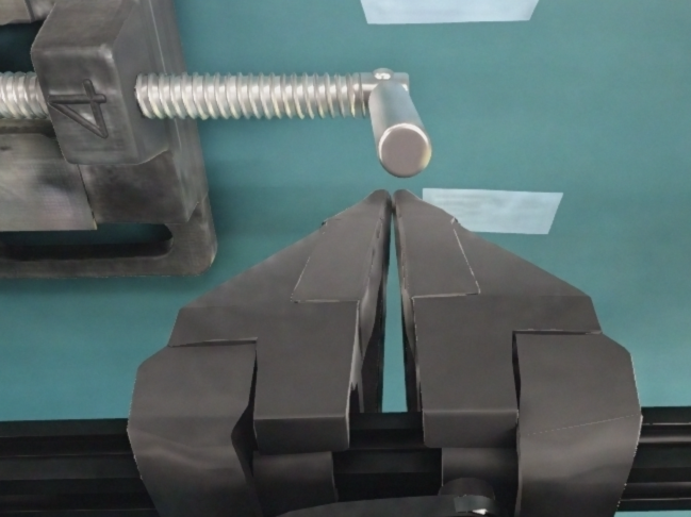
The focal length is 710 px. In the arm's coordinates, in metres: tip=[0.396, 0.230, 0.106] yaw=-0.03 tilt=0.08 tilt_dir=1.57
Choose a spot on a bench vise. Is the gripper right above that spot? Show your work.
Bench vise: pixel (75, 120)
Going straight down, the gripper lands at: (392, 80)
Gap right in the image ≈ -0.083 m
Gap up in the image ≈ 0.010 m, after correcting for the viewing angle (in raw pixels, the point is below the landing spot)
Image right, in the arm's axes = (cos(yaw), sin(yaw)) = (cos(-0.03), sin(-0.03)) = (1.000, -0.030)
Image up, in the arm's axes = (-sin(yaw), cos(yaw)) = (0.030, 1.000)
Move = gap right * image right + gap up * image up = -0.083 * (1.000, -0.030) + 0.010 * (0.030, 1.000) = (-0.083, 0.012) m
Goal = tip + move = (0.396, 0.230) + (-0.083, 0.012) = (0.313, 0.242) m
Distance to move = sqrt((-0.083)^2 + 0.012^2) = 0.084 m
Lined up (within 0.02 m)? 0.084 >= 0.02, so no
